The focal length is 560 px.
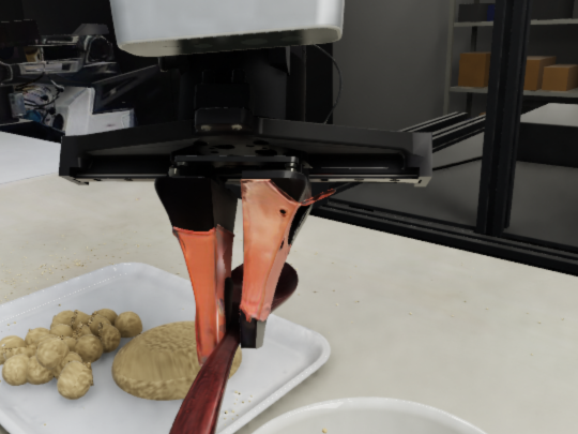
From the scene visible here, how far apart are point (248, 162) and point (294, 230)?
0.044 meters

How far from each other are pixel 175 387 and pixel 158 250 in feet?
0.868

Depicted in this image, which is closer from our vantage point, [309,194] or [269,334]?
[309,194]

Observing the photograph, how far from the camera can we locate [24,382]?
370 mm

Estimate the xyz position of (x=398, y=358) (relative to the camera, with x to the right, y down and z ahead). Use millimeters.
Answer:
(77, 99, 398)

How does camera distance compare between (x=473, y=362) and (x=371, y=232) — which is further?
(x=371, y=232)

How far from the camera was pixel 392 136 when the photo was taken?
9.16 inches

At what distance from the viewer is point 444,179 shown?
900mm

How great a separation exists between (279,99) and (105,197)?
0.621 metres

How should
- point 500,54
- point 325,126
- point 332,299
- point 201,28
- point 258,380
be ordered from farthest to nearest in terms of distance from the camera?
point 500,54, point 332,299, point 258,380, point 325,126, point 201,28

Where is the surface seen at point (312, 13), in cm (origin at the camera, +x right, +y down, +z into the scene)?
(0.7, -6.0, 16.4)

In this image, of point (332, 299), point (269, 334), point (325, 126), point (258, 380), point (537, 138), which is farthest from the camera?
point (537, 138)

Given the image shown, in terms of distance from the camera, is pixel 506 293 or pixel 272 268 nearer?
pixel 272 268

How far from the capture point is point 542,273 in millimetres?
523

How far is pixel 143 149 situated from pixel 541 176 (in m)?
0.808

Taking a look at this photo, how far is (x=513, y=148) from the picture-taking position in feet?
2.144

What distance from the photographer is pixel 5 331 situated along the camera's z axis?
43.8cm

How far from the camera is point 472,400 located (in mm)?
353

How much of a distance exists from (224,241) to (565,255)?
501 millimetres

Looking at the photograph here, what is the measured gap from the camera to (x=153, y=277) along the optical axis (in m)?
0.518

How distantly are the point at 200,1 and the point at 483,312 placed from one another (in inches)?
14.60

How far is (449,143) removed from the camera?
1.143 meters

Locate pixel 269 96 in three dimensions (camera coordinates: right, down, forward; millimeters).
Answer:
(-8, -48, 225)
